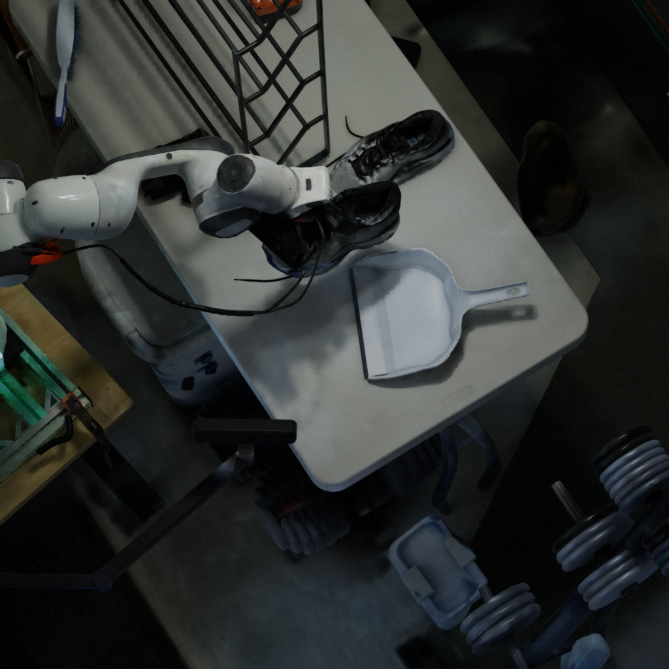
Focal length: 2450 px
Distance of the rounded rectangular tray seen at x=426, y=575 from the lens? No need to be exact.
5.1 metres.
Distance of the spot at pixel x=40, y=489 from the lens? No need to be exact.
4.7 metres.
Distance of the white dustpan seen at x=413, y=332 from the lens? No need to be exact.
4.7 metres.
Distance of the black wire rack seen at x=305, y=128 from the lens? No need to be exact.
4.6 metres.
